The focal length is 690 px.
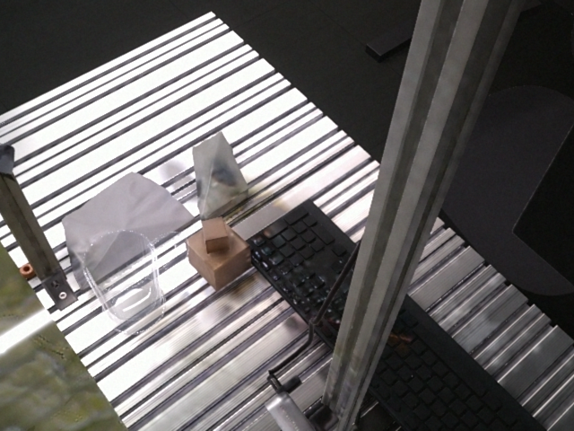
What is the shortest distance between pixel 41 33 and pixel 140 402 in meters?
1.754

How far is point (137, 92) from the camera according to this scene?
1.135 m

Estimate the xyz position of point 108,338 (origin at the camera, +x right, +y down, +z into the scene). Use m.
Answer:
(-0.235, 0.162, 0.909)

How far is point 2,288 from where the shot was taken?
92.9 cm

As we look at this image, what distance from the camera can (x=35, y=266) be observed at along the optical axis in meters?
0.869

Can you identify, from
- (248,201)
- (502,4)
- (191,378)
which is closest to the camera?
(502,4)

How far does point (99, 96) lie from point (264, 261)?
0.420 m

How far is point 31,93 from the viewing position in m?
2.124

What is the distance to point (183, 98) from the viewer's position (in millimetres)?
1139

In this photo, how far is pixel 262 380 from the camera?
2.864 ft

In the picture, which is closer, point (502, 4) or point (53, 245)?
point (502, 4)

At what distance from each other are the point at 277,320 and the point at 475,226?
573 millimetres

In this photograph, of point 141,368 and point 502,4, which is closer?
point 502,4

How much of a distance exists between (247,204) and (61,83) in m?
1.357

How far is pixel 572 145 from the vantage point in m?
0.699

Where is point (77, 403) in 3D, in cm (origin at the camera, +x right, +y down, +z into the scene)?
(-25.6, 23.0, 84.7)

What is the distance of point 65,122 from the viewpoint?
109.4 centimetres
